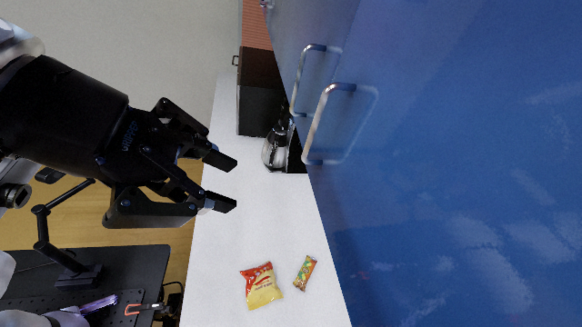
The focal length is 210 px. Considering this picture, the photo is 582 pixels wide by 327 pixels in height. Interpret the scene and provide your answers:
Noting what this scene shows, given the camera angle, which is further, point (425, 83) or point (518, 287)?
point (425, 83)

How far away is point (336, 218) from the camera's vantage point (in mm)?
227

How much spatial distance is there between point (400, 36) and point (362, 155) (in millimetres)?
91

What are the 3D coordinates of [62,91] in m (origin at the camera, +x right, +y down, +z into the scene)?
(-0.144, -0.045, 0.131)

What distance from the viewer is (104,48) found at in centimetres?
144.6

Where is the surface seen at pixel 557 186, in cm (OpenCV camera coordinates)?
(9.3, 0.8, 7.2)

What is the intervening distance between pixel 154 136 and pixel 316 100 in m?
0.204

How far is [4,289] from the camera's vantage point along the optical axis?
366 millimetres

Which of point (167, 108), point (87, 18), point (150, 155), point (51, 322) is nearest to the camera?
point (150, 155)

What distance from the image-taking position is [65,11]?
1.276 meters

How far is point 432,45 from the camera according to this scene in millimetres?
119

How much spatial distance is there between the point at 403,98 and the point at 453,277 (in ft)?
0.352

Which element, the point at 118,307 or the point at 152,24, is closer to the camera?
the point at 118,307

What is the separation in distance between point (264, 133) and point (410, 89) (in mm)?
1076

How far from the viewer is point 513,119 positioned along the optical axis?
0.276ft

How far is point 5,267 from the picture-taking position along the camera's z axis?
1.209 ft

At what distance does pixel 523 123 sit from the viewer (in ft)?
0.266
